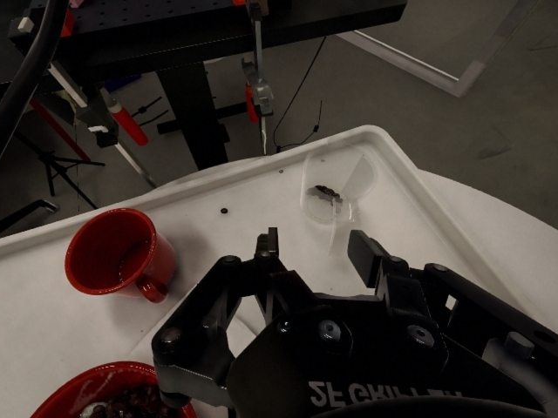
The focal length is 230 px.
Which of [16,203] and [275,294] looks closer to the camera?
[275,294]

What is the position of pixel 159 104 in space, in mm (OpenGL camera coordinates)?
(-817, 712, -1496)

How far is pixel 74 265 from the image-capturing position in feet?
0.711

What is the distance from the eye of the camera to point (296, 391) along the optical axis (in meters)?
0.061

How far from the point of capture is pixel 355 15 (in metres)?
0.279

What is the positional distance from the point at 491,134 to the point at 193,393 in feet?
6.220

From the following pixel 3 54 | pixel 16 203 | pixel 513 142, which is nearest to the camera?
pixel 3 54

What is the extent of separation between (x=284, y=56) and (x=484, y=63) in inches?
47.43

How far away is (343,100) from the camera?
1.552 metres

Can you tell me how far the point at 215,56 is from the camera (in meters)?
0.258

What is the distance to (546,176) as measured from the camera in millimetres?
1317

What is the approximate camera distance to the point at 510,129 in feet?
4.816

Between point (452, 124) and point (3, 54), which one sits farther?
point (452, 124)

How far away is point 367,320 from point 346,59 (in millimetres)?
2075

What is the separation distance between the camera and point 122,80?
4.980 feet

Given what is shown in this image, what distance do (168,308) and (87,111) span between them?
24.2 centimetres

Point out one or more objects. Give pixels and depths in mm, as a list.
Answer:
- red mug [108, 244]: 264 mm
- clear plastic cup [354, 168]: 306 mm

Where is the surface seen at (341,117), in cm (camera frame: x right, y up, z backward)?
(36.8, 56.3, -147.7)
